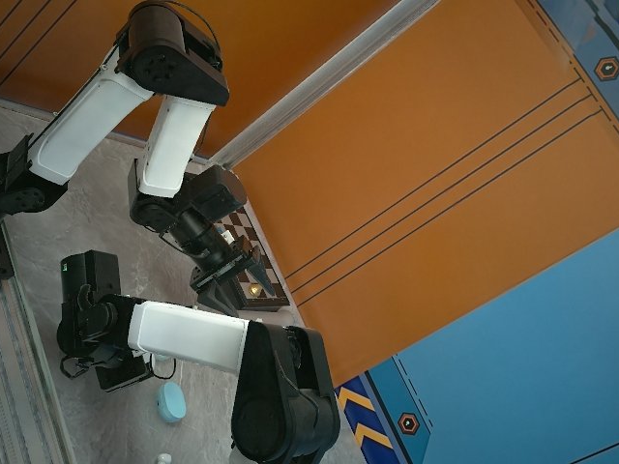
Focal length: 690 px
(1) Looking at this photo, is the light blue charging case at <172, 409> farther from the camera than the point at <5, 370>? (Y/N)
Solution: Y
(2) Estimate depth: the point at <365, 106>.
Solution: ~5.1 feet
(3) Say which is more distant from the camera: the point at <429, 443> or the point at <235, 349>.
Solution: the point at <429, 443>
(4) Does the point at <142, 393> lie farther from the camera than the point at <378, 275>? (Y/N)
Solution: N
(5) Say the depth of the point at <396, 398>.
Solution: ~4.7 feet
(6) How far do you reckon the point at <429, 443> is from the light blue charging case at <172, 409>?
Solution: ~2.0 feet
